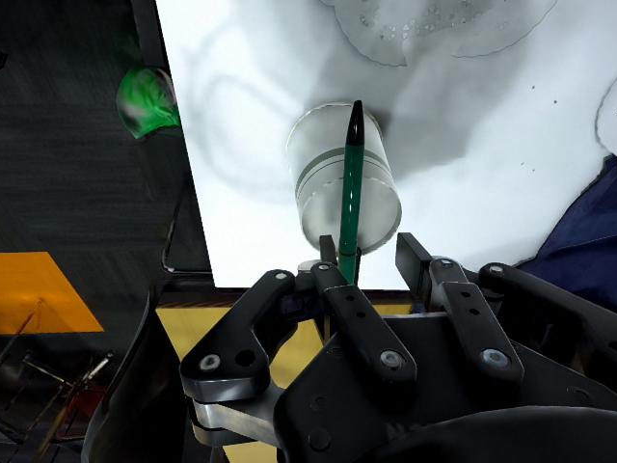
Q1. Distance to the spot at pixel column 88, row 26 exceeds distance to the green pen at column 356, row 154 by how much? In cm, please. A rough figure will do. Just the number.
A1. 63

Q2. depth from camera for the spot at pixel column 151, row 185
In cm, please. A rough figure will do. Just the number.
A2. 107

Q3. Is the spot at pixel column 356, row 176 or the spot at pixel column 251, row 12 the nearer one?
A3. spot at pixel column 356, row 176

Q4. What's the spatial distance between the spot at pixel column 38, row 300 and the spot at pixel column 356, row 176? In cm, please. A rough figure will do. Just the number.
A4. 193

